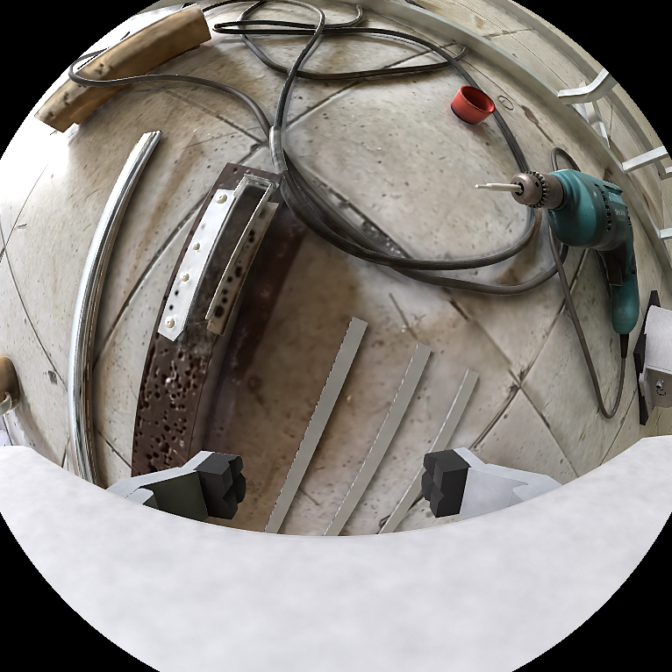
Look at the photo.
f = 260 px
Question: Estimate the distance from the camera to the teal electric drill at x=602, y=213. Measure in mm. Just the number.
Answer: 123

Question: the depth at the shiny metal strip at x=71, y=383 (mm)? Just the number.
Answer: 152

Question: So how far away from us is the red plastic cap at x=465, y=103 in this picture (mm)? Just the number.
Answer: 153

Question: what is distance between the teal electric drill at x=602, y=213 and the red plastic cap at x=465, y=103
Measure in mm. Just the number.
Answer: 159

Question: In this picture, how far from the camera is the dark cable at x=296, y=197 (mm)? Just the number.
Answer: 146

Question: Where along the depth axis is the dark brown beam at x=194, y=307, counting from the camera (mm)? Just the number.
Answer: 143

Question: Check which of the spot at pixel x=562, y=519 and the spot at pixel x=153, y=376 is farther from the camera.
Answer: spot at pixel x=153, y=376

